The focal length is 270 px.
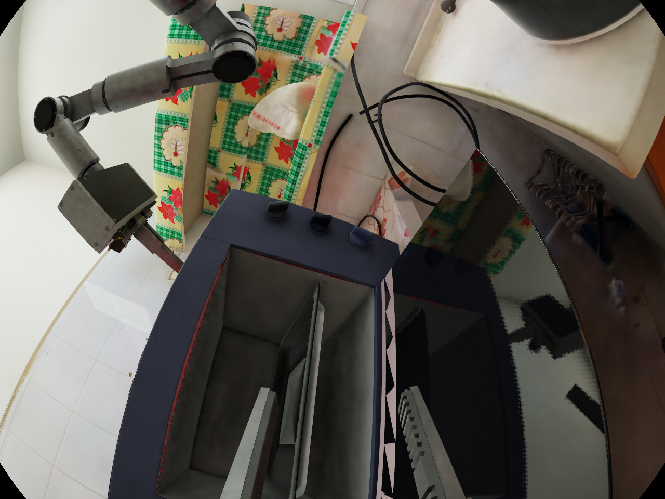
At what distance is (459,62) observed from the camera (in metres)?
0.36

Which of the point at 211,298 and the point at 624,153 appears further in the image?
the point at 211,298

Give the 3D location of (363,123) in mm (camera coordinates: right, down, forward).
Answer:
(82, -331, 665)

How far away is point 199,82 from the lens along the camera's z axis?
0.944ft

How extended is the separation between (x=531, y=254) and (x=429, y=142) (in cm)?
63.8

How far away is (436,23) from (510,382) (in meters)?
0.72

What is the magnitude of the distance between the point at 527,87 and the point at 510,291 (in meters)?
0.22

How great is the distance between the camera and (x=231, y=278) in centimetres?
40.0

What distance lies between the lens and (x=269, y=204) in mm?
382

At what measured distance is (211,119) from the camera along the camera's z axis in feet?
2.51

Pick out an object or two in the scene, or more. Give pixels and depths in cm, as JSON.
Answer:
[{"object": "black power cord", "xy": [421, 181], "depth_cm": 55.3}, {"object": "dark brown rack", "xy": [572, 169], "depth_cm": 52.4}]

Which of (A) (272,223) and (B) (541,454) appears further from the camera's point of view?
(A) (272,223)

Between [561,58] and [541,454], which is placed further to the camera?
[561,58]

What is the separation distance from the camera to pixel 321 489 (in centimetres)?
29.1

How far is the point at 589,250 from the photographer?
63.1 centimetres

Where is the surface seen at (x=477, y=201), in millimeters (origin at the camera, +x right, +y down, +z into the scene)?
(124, -41, 209)

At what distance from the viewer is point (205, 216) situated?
3.270ft

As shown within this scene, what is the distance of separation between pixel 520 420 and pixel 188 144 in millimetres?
870
